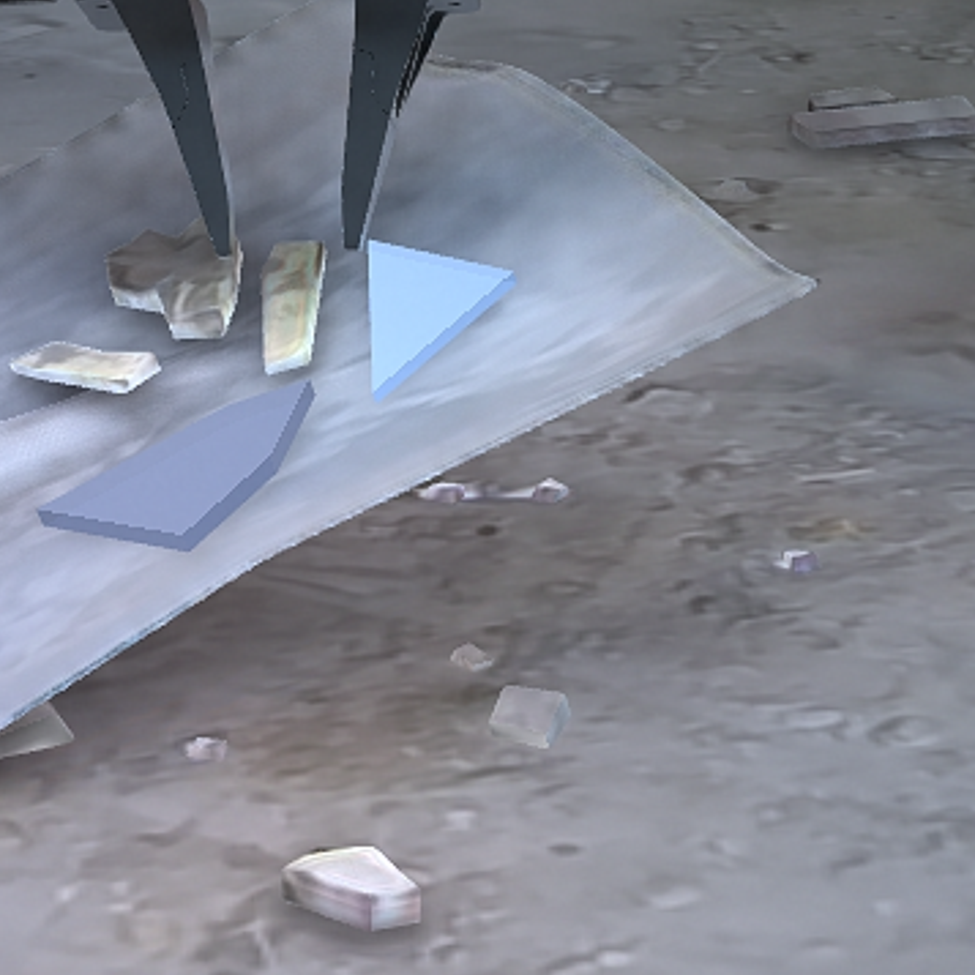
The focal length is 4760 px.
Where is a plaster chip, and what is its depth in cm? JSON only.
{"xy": [353, 880], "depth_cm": 105.6}
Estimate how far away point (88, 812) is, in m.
1.110
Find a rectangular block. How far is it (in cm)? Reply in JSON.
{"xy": [913, 121], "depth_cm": 152.5}
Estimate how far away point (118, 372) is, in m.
1.209
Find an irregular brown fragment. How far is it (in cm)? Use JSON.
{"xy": [206, 309], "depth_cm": 122.5}
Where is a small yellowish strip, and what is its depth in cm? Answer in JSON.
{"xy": [288, 274], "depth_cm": 124.1}
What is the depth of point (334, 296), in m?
1.236
